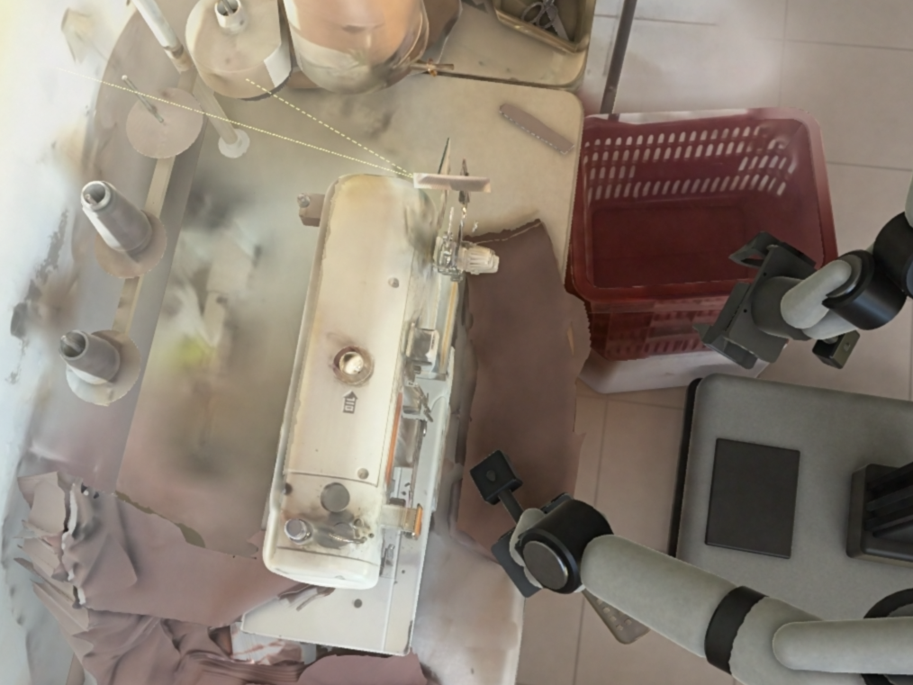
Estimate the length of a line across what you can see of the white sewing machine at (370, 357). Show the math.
Real size ≈ 49.9 cm
Edge pixels: (329, 645), (396, 177)
Apparent size = √((396 - 329)² + (645 - 177)²) = 473 px
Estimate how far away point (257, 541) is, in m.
1.046
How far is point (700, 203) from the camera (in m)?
2.054
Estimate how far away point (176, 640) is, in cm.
106.5
